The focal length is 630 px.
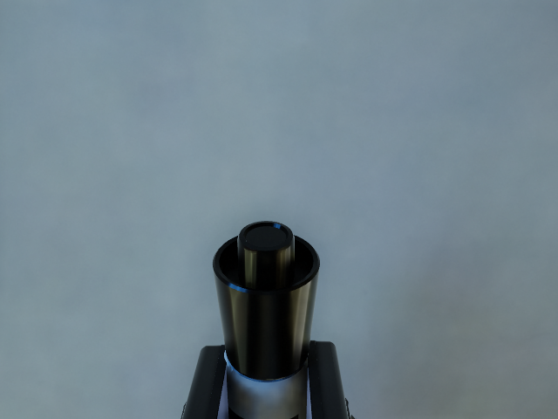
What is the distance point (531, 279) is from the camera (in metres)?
0.168

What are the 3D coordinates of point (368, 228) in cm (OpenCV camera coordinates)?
(2.2, 0.5, 15.9)

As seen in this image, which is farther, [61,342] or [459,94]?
[61,342]

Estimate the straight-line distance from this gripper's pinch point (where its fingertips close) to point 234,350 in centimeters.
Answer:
2.3

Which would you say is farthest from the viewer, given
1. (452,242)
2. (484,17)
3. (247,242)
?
(452,242)

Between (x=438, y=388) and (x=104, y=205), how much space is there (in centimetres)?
10.5

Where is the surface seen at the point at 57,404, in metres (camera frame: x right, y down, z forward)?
(-0.061, 0.054, 0.175)

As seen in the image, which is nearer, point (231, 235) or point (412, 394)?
point (231, 235)

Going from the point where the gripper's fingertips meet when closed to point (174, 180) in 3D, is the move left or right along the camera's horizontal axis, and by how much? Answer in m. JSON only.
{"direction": "left", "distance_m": 0.022}

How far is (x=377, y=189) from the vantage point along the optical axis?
0.508 ft

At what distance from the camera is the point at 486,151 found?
0.501 ft

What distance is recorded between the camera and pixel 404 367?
0.177m

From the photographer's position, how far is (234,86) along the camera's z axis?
143 millimetres

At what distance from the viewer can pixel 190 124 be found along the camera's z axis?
5.74 inches

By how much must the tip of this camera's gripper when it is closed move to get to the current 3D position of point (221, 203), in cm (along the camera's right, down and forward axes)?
(-1.2, -4.0, 1.6)

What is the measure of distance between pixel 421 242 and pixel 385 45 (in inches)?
1.99

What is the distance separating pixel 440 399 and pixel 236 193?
0.283 ft

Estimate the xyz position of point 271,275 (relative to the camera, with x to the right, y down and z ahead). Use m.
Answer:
(-0.001, 0.012, 0.111)

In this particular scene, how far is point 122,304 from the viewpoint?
0.536ft

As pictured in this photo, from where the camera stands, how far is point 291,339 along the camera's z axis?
0.115 m

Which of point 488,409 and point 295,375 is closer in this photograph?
point 295,375

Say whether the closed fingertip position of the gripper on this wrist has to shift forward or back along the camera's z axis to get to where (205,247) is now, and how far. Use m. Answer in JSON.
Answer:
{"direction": "forward", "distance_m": 0.020}

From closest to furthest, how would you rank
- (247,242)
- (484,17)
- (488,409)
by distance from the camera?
1. (247,242)
2. (484,17)
3. (488,409)

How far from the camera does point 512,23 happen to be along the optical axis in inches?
5.55

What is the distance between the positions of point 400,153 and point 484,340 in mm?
61

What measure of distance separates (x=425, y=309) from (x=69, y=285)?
9.3cm
